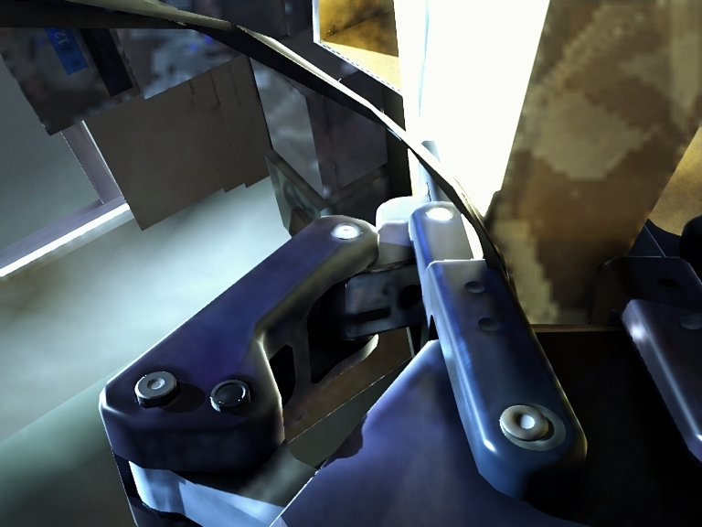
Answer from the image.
Point (571, 69) and point (483, 78): distance, in centimetres? A rough figure will do. Answer in a sentence.
Answer: They're about 3 centimetres apart.
Which object lies further away from the lens, point (160, 84) or point (571, 69)? Answer in a sentence.
Answer: Point (160, 84) lies farther out.
Report the depth value at point (632, 186). Measure in centimetres. A rough figure will do. Answer in a sentence.
Answer: Point (632, 186) sits about 9 centimetres away.
distance camera point (483, 78)
Measure in centimetres. A rough figure will do. Tell me briefly.
Answer: About 10 centimetres.
Which object, point (361, 40) or point (157, 65), has more distance to the camera? Tell me briefly.
Answer: Probably point (157, 65).
distance camera point (654, 91)
Measure in centimetres. A rough figure will do. Answer in a sentence.
Answer: It's 8 centimetres away.
How far does point (654, 91) sit from point (632, 186), in centimetres? A rough figure will do. Tell me briefly.
Answer: Somewhere around 2 centimetres.
